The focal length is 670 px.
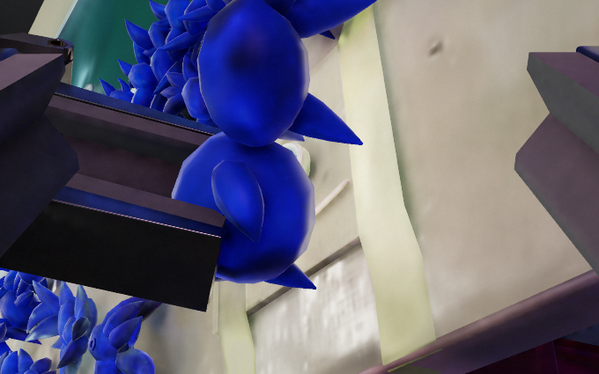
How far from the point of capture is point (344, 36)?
32.3 centimetres

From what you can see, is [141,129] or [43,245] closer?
[43,245]

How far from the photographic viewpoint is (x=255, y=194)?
5.82 inches

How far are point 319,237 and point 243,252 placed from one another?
0.139 meters

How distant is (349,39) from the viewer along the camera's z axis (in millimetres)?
318

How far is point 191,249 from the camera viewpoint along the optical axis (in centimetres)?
14.4

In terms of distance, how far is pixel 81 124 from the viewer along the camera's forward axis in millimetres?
182

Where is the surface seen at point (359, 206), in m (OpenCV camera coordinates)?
(0.025, 0.008, 0.273)

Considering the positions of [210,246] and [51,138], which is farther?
[210,246]

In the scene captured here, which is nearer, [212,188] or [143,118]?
[212,188]

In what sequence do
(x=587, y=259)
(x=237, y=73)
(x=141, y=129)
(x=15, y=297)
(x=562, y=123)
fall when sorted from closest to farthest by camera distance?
(x=587, y=259) < (x=562, y=123) < (x=237, y=73) < (x=141, y=129) < (x=15, y=297)

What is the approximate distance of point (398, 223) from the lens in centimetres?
25.2

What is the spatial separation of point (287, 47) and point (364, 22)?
6.97 inches

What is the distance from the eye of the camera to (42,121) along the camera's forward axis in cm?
10.6

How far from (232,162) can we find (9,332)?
56.9 cm

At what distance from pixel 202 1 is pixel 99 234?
0.961 ft

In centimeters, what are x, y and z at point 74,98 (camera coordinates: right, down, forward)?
(-6.3, -2.5, 18.7)

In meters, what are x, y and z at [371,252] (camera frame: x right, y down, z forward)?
(0.028, 0.025, 0.262)

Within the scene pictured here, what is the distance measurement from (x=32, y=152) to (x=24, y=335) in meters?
0.602

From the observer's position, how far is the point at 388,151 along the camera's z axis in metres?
0.268

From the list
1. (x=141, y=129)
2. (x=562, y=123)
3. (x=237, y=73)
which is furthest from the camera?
(x=141, y=129)

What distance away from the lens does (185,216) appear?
14.8 cm

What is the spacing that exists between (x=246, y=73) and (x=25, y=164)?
57mm
